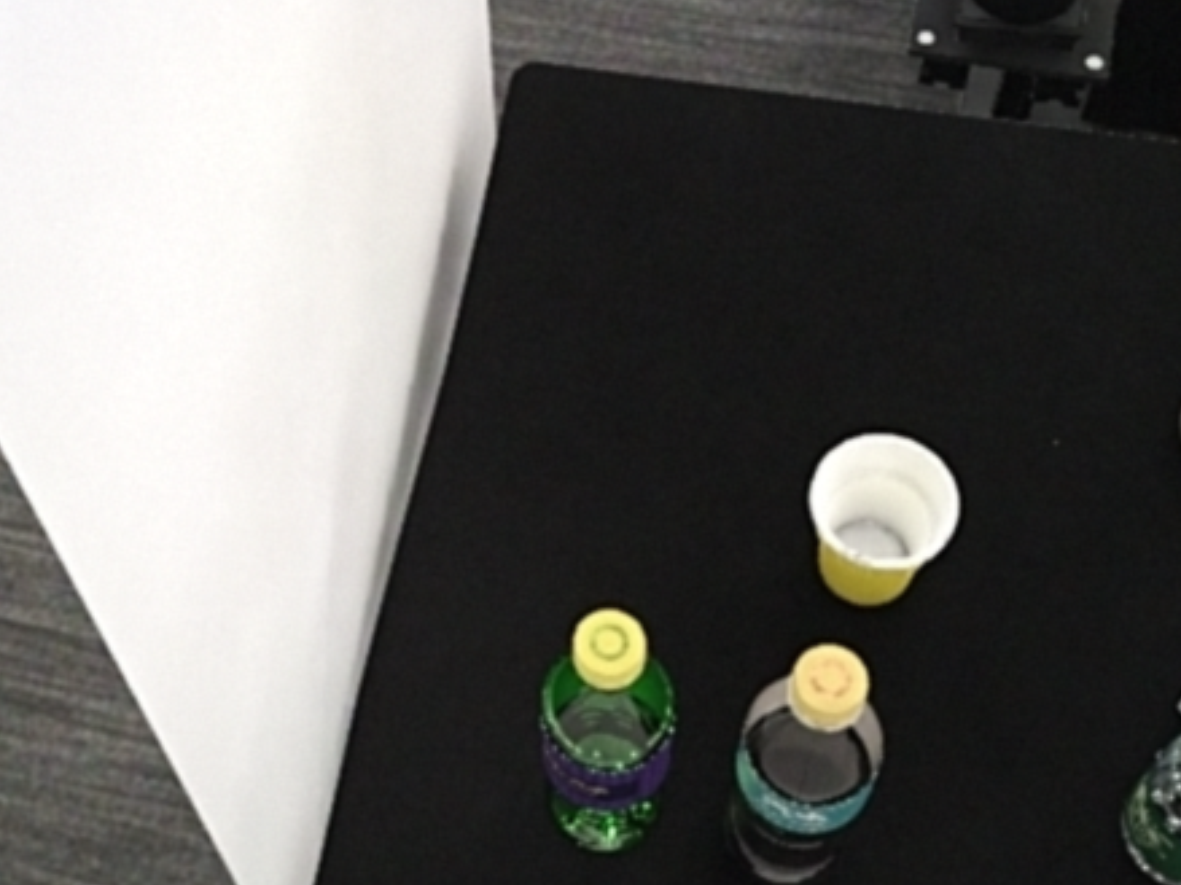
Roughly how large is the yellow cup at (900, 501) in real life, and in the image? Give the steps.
Real size: about 7.3 cm
Opposite edges: (812, 501), (957, 501)
Apparent size = 957 - 812 = 145 px
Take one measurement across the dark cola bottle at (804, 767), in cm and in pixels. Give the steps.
Real size: about 6.0 cm
Opposite edges: (740, 746), (871, 790)
Apparent size = sqrt((871 - 740)^2 + (790 - 746)^2) = 138 px
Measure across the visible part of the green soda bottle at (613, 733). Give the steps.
Real size: about 5.9 cm
Opposite edges: (541, 733), (671, 733)
Apparent size = 671 - 541 = 130 px
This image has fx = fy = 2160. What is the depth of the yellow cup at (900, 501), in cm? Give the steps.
Depth = focal length * real size / apparent size = 2160 * 7.3 / 145 = 108.7 cm
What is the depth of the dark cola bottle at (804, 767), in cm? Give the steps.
Depth = focal length * real size / apparent size = 2160 * 6.0 / 138 = 93.9 cm
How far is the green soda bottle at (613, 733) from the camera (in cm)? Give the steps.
Depth = focal length * real size / apparent size = 2160 * 5.9 / 130 = 98.0 cm
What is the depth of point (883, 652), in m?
1.160
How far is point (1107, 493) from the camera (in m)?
1.191
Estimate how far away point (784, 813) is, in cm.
98.1
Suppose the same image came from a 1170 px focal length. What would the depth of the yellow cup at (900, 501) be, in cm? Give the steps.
Depth = focal length * real size / apparent size = 1170 * 7.3 / 145 = 58.9 cm
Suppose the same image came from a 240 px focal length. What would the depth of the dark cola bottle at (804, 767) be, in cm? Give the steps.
Depth = focal length * real size / apparent size = 240 * 6.0 / 138 = 10.4 cm
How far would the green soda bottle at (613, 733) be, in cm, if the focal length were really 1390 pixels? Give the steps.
Depth = focal length * real size / apparent size = 1390 * 5.9 / 130 = 63.1 cm
